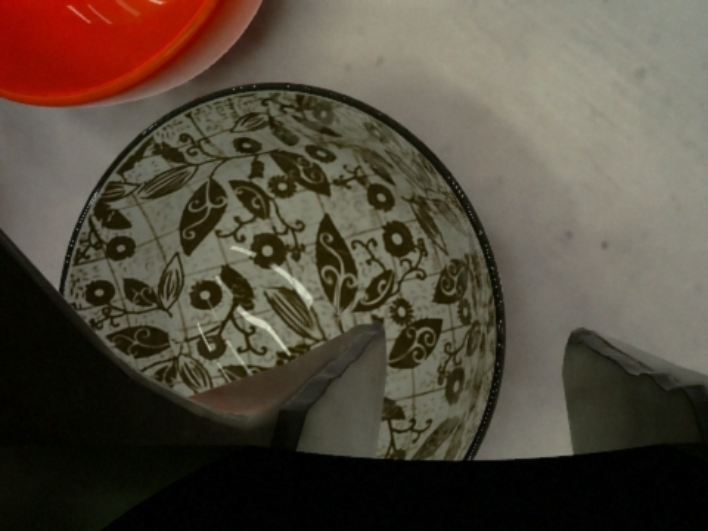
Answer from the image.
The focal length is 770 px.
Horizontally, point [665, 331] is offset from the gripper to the right.
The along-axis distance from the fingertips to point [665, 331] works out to 5.3 centimetres.
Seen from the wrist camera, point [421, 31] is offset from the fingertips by 1.5 centimetres left.
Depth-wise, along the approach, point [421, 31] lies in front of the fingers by 12.8 centimetres.
